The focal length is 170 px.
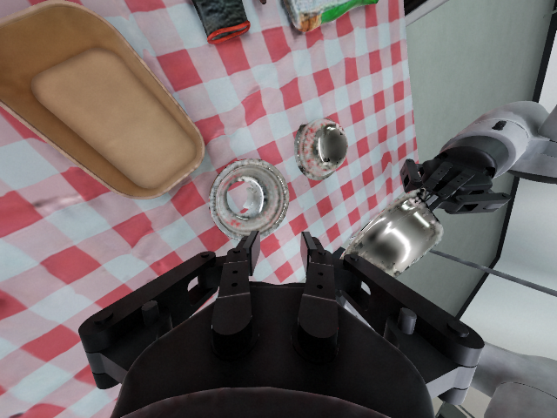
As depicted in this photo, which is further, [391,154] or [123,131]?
[391,154]

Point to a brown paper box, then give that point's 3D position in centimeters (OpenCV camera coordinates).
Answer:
[109, 135], at (-20.4, -8.9, 20.1)

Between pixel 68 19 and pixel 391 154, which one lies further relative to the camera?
pixel 391 154

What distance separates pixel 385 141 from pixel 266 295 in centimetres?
52.8

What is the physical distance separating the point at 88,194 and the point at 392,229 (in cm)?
35.1

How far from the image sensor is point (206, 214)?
0.916 feet

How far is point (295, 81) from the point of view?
0.30 meters

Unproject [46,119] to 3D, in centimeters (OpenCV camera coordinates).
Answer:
(-22.9, -8.8, 16.4)

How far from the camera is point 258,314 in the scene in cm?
6.2

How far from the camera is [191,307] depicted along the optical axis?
0.290 feet

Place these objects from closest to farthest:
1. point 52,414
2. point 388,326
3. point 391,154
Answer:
point 388,326
point 52,414
point 391,154

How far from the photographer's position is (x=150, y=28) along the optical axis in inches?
7.98

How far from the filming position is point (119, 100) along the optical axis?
0.20 metres

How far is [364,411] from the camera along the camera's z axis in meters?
0.02

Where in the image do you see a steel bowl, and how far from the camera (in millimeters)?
(271, 208), 312 millimeters

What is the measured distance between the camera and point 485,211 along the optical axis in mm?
219

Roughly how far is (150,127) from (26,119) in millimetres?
93

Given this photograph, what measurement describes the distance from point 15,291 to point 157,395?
328mm

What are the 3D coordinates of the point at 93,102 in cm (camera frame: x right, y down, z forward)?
(-21.0, -12.1, 18.9)
